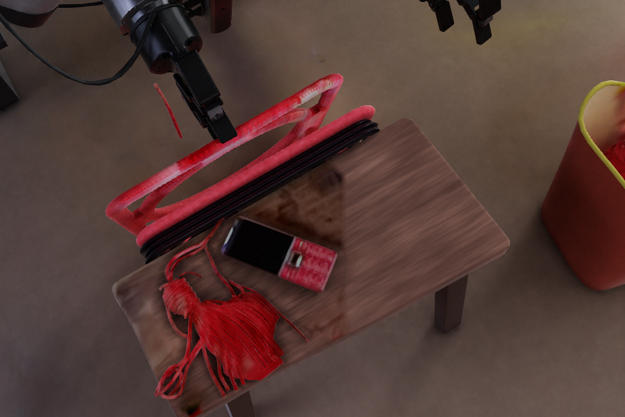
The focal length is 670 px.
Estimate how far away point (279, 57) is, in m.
1.22
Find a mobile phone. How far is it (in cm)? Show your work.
Location: (279, 251)
Edges: (229, 233), (330, 273)
Apparent span = √((330 - 229)² + (273 - 233)²) = 109 px
True span ≈ 12.0 cm
Depth = focal length × true span / apparent span = 670 × 12.0 / 109 = 73.8 cm
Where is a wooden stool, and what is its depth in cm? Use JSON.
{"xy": [408, 198], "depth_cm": 76.3}
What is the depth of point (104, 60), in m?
1.26
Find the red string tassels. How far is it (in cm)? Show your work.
Location: (222, 327)
Edges: (164, 270), (243, 384)
Apparent span = √((243 - 164)² + (384 - 270)²) = 139 px
True span ≈ 15.2 cm
Depth = focal length × true span / apparent span = 670 × 15.2 / 139 = 73.3 cm
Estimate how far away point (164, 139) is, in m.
1.18
